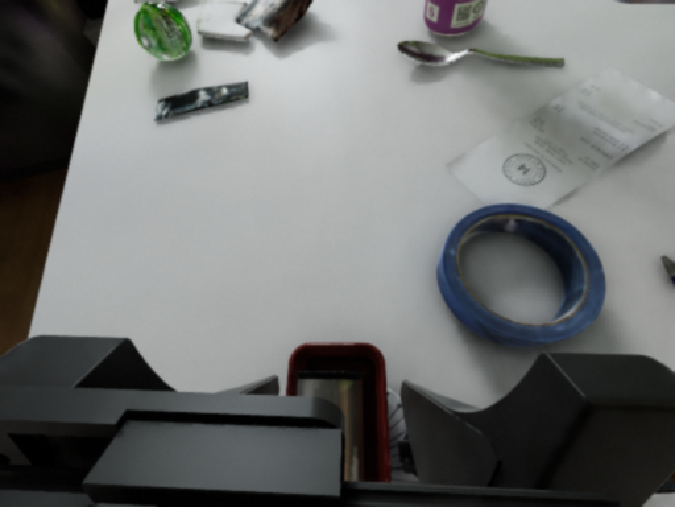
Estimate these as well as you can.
> Determine whether the flat strip near 164,110 is located at a distance greater than 24cm from the camera. (yes/no)
Yes.
> Who's farther from the camera here, the green ball near 172,44 or the receipt near 567,159?
green ball
> How far is the point at 241,342 from where the picture was taken, in centimeters? No need to be exact. Digits only.
21
> How far are the green ball near 172,44 and the flat strip near 164,110 from each other, in centimeters? No need to be exact. Digits only.
9
> what depth is the whitish flat slab near 224,23 at
In centimeters, please. No need to be exact. Digits only.
38
